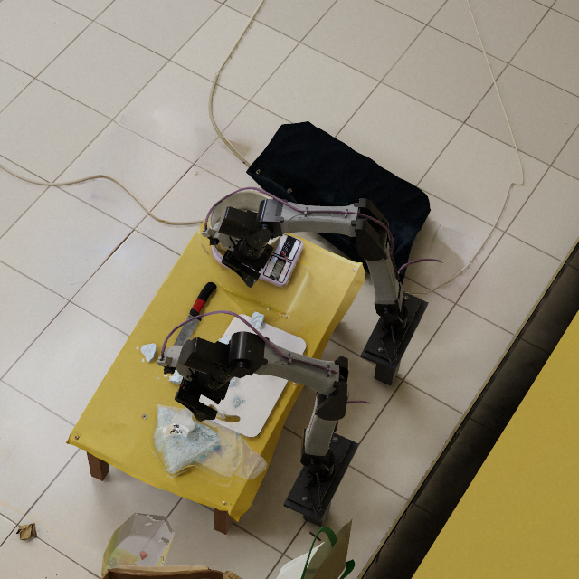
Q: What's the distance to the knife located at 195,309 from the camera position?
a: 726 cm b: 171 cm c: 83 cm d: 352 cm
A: d: 352 cm
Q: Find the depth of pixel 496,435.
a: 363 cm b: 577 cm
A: a: 363 cm
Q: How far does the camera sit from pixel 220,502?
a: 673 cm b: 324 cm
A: b: 324 cm
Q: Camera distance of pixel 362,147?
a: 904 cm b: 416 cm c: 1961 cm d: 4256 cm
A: b: 416 cm
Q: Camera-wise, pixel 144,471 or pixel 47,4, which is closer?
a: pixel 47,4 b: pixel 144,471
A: b: pixel 144,471
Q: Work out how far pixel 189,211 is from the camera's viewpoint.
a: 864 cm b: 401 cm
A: b: 401 cm
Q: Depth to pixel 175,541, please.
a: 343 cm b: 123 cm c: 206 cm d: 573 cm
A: a: 343 cm
